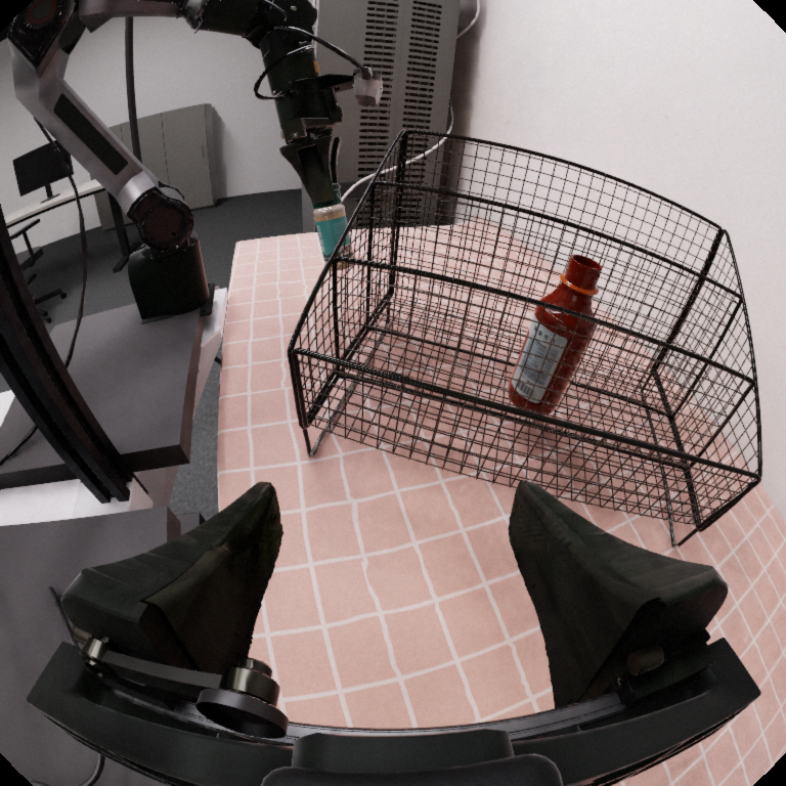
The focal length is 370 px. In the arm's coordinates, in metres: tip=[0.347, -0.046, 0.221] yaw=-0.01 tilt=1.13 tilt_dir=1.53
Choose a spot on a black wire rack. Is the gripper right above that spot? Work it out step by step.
Black wire rack: at (713, 517)
Going straight down, the gripper lands at: (378, 609)
Gap right in the picture ≈ 0.266 m
Gap up in the picture ≈ 0.021 m
Picture right, in the arm's axes = (cos(yaw), sin(yaw)) = (cos(-0.01), sin(-0.01)) = (1.000, -0.010)
Picture up, in the arm's axes = (-sin(yaw), cos(yaw)) = (0.010, 1.000)
Move = gap right × picture right + gap up × picture up = 0.266 × (1.000, -0.010) + 0.021 × (0.010, 1.000) = (0.266, 0.018) m
New position = tip + move = (0.347, -0.046) + (0.266, 0.018) = (0.613, -0.028) m
Distance to move = √(0.266² + 0.018²) = 0.267 m
Lined up (within 0.02 m)? 0.267 ≥ 0.02, so no
